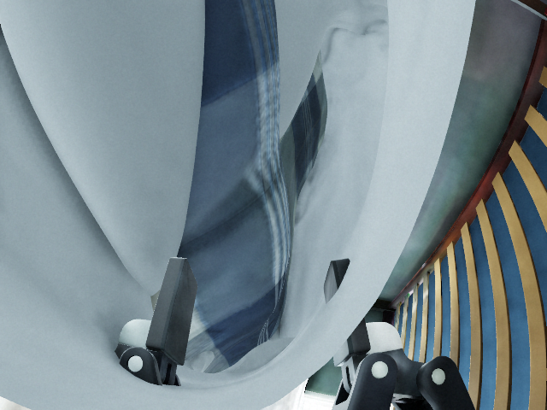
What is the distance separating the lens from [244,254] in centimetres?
16.5

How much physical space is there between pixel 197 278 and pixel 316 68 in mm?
485

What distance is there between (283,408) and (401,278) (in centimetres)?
152.1

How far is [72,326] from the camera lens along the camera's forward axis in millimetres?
43

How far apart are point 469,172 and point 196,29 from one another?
1.204 m

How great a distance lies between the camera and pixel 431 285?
46.94 inches

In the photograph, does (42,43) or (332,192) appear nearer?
(42,43)

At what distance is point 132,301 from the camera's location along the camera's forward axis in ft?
0.324

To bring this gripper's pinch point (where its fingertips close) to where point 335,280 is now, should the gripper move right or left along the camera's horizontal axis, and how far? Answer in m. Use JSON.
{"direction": "right", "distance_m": 0.027}

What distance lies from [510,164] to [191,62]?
3.574 feet

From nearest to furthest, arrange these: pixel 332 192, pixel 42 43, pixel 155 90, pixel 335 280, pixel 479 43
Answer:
pixel 42 43, pixel 155 90, pixel 335 280, pixel 332 192, pixel 479 43

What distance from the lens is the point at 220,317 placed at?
0.175 m

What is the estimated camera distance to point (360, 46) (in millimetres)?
501

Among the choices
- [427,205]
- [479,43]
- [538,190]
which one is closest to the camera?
[538,190]

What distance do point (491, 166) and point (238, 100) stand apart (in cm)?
106.9

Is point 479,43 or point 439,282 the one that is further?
point 439,282

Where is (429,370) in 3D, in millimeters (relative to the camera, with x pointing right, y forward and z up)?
(45, 52, -47)

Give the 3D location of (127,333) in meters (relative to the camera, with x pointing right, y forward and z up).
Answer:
(-0.048, 0.067, -0.043)

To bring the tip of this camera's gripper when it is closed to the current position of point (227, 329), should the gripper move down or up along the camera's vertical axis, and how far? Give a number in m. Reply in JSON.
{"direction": "down", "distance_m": 0.078}

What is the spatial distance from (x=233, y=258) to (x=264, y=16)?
14.6cm

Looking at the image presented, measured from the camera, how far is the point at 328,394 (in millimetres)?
1401

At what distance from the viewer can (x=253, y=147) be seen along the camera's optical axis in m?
0.146

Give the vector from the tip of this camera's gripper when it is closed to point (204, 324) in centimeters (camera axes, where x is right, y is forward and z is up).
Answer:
(-4.5, 6.6, -6.2)

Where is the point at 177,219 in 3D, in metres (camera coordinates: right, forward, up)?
(-0.046, 0.115, -0.007)

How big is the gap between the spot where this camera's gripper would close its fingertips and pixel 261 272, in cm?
8.6

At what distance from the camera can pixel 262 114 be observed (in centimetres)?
14.2

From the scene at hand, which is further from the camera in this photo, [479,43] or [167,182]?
[479,43]
